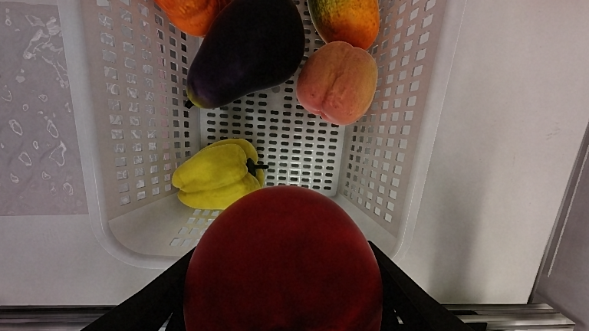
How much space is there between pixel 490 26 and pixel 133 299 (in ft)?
1.291

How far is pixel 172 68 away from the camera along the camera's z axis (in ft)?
0.713

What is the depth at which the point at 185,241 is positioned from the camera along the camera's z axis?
263 mm

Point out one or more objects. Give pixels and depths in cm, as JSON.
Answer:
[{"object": "long purple eggplant", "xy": [261, 39], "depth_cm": 14.2}, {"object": "yellow bell pepper", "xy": [223, 165], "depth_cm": 16.4}, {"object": "white plastic basket", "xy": [151, 240], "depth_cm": 16.3}, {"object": "pinkish-orange peach", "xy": [350, 73], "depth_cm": 14.6}]

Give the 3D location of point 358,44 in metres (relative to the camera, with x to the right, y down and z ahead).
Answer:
(0.062, -0.118, 0.173)

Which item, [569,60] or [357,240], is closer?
[357,240]

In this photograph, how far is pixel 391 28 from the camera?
0.545ft

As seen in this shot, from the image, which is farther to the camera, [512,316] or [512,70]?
[512,316]

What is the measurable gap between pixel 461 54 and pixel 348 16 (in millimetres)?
174

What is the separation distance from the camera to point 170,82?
0.598 ft

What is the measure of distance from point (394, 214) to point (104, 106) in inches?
9.78

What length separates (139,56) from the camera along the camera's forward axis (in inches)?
6.01

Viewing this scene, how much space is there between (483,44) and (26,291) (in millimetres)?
729

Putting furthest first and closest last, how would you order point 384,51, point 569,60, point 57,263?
point 57,263 → point 569,60 → point 384,51

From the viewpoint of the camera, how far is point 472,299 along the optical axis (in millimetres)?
299

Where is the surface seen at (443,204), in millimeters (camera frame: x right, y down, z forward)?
(220, 58, 263)

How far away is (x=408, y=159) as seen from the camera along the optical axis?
147mm

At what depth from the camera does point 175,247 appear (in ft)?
0.525
